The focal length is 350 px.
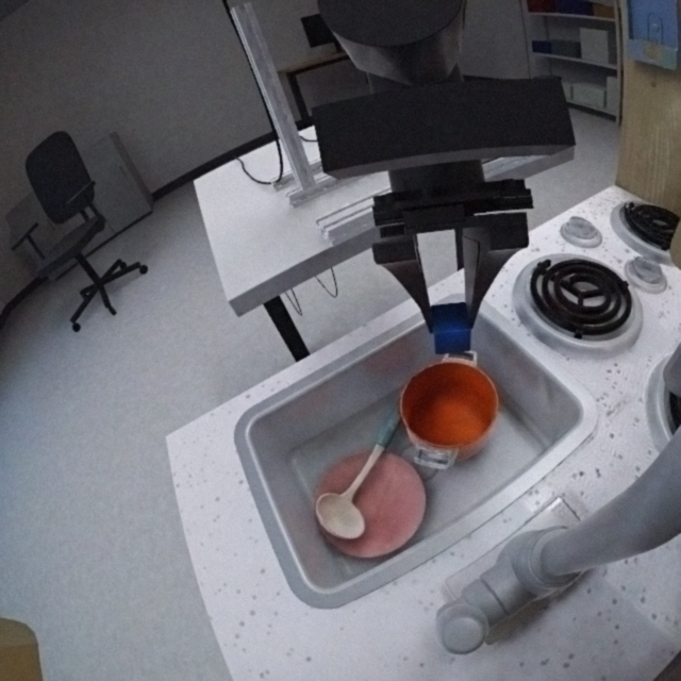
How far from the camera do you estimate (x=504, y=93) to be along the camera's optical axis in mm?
89

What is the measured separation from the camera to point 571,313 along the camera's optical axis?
0.841 ft

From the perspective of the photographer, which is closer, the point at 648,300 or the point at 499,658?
the point at 499,658

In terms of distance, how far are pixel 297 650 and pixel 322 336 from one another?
1.06m

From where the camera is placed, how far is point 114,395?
4.322 feet

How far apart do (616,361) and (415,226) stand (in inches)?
8.77

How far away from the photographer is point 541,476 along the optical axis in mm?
200

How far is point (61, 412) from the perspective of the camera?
1359 mm

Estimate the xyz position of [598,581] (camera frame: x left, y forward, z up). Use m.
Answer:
(-0.161, 0.142, -0.150)

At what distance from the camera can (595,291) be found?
0.27 meters

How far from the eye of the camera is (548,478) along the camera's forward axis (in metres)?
0.20

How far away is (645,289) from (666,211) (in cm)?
17.8

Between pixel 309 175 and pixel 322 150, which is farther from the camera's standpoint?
pixel 309 175

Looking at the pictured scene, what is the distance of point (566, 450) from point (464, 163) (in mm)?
198

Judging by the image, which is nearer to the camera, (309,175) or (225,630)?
(225,630)

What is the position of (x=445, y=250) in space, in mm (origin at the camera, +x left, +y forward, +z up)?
(-418, 1338, 359)

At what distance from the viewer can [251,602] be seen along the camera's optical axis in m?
0.19
